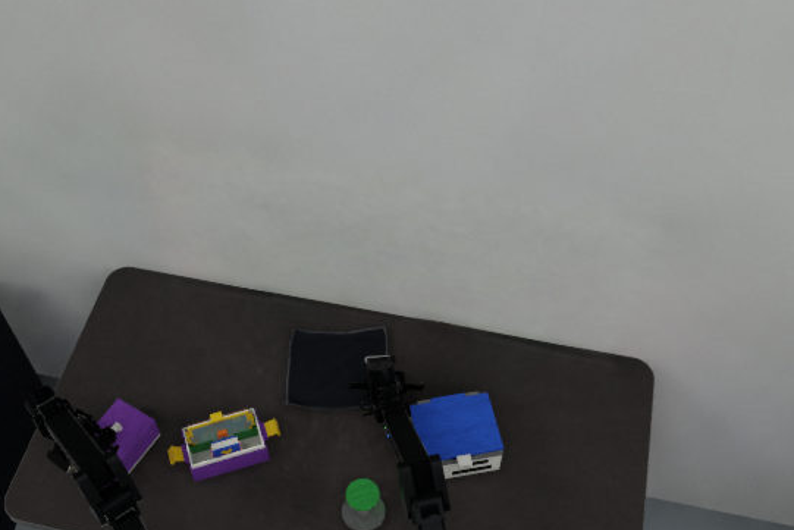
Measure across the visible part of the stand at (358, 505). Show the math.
Physical span ≈ 9.4 cm
Edge pixels: (341, 505), (384, 505)
Apparent span = 384 − 341 = 43 px
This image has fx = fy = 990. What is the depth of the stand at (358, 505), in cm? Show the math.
Distance = focal length × physical span / apparent span = 990 × 9.4 / 43 = 216.4 cm
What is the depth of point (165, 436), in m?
2.304
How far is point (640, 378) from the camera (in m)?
2.354
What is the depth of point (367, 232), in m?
2.250
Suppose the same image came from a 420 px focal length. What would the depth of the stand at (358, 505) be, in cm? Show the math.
Distance = focal length × physical span / apparent span = 420 × 9.4 / 43 = 91.8 cm
